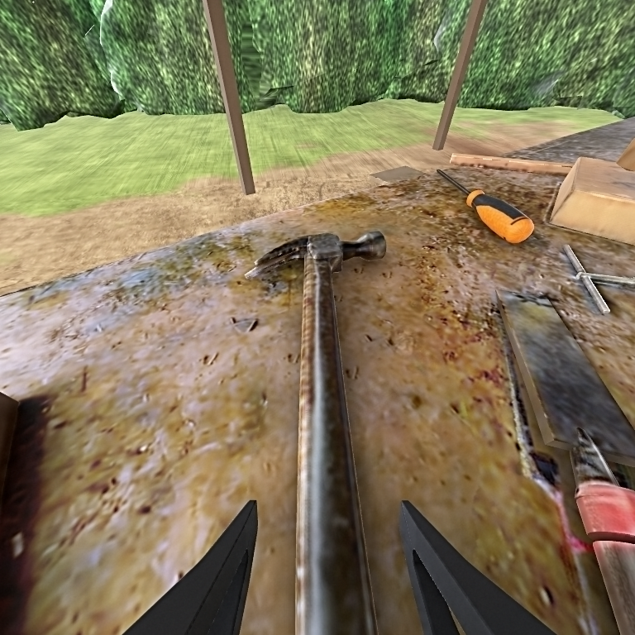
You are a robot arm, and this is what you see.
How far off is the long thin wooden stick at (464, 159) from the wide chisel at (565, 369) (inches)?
18.0 inches
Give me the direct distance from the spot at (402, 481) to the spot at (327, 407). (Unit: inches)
2.2 inches
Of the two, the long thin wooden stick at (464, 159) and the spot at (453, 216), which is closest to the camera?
the spot at (453, 216)
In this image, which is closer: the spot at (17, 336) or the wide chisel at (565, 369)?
the wide chisel at (565, 369)
